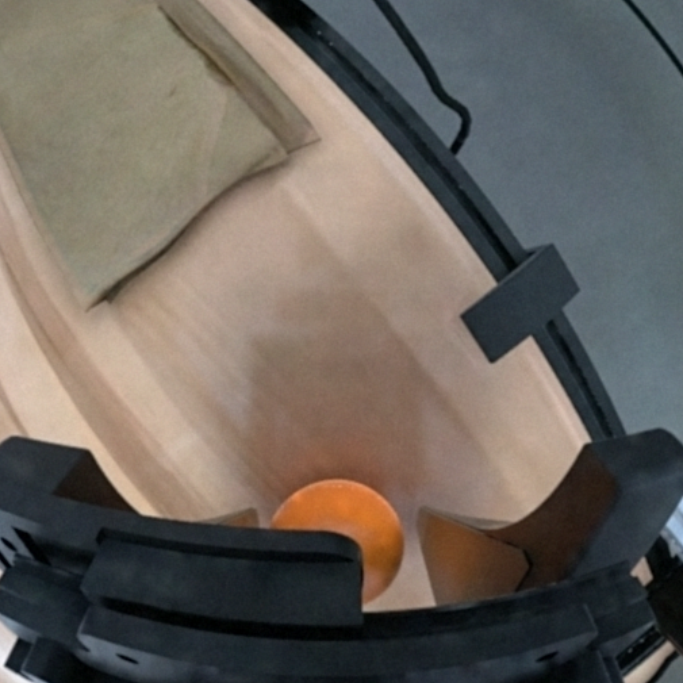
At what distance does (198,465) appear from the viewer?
16.2 centimetres

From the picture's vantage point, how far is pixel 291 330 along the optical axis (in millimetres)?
157

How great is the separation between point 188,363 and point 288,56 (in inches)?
5.64

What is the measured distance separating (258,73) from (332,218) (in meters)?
0.074

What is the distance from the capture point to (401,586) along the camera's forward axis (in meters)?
0.171

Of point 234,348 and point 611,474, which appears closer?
point 611,474

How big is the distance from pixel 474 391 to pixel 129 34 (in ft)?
0.763

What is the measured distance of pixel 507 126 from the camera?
3.116ft

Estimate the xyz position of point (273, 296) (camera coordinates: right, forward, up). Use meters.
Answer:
(-0.027, 0.155, 0.018)

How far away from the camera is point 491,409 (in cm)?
16.2

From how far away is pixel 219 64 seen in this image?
0.140m

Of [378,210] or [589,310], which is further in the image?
[589,310]

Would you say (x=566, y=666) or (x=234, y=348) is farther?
(x=234, y=348)

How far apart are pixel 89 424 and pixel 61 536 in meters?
0.152

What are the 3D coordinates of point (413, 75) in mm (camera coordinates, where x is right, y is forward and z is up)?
(211, 929, 744)

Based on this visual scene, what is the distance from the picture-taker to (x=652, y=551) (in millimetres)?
177

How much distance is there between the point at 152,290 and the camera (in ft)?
0.503
